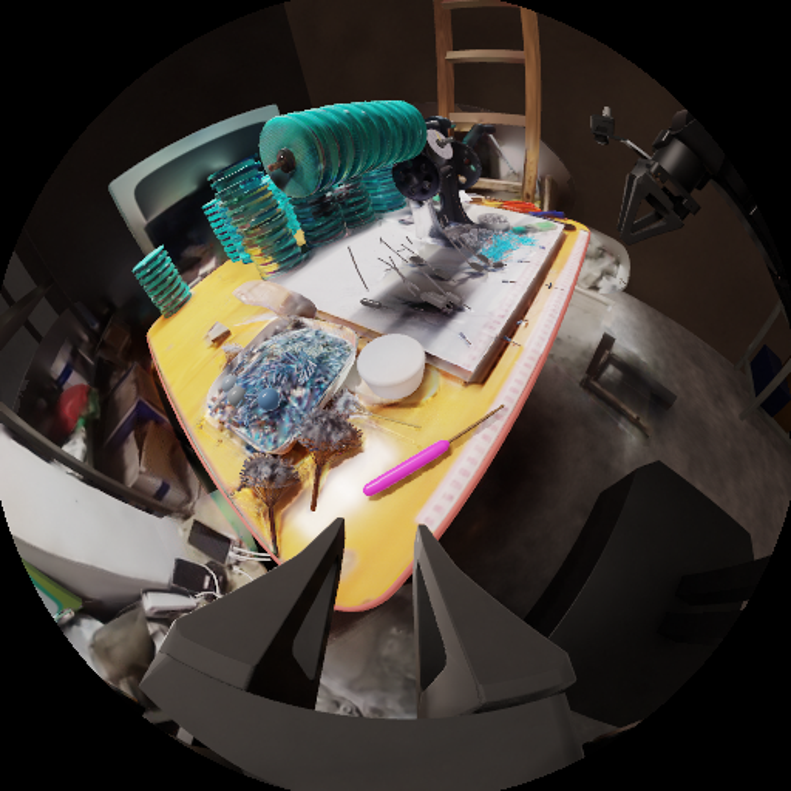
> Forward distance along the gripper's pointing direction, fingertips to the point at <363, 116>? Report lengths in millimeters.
About 128 mm, forward only.
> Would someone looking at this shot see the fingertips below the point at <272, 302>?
Yes.
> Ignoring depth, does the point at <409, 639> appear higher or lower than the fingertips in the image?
In the image, the point at <409, 639> appears lower than the fingertips.
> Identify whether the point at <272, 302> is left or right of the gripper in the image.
It's left for the point at <272, 302>.
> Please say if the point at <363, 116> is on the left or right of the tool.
I'm going with left.
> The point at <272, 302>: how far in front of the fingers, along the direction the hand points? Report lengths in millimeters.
Estimated 214 mm.
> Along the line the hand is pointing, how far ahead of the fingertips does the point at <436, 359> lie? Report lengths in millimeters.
The point at <436, 359> is 146 mm ahead.
